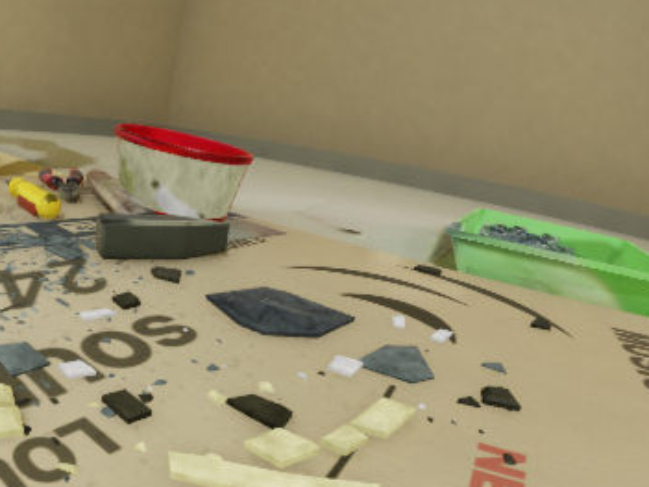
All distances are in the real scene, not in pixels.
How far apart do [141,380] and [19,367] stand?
5.7 centimetres

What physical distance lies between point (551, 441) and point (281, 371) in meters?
0.147

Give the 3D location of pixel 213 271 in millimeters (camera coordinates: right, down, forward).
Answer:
(-91, 24, 341)

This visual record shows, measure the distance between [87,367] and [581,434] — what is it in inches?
9.80

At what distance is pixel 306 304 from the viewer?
29.7cm

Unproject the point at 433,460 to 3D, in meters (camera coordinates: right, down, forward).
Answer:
(0.049, 0.092, 0.163)

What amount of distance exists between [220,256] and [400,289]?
169mm

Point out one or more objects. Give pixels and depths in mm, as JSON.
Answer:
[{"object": "yellow screwdriver", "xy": [39, 204], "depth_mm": 355}, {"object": "hammer", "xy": [135, 221], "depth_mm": 314}]

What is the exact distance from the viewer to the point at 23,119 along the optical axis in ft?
5.446

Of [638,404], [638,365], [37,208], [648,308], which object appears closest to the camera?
[638,404]

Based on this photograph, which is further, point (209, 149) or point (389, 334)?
point (209, 149)

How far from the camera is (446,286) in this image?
423mm

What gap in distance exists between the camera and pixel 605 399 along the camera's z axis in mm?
223

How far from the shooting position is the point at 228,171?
0.467m

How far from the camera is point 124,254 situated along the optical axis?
12.29 inches

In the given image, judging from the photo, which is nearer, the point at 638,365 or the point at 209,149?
the point at 638,365

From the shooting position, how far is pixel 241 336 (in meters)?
0.243

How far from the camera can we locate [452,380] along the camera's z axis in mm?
234
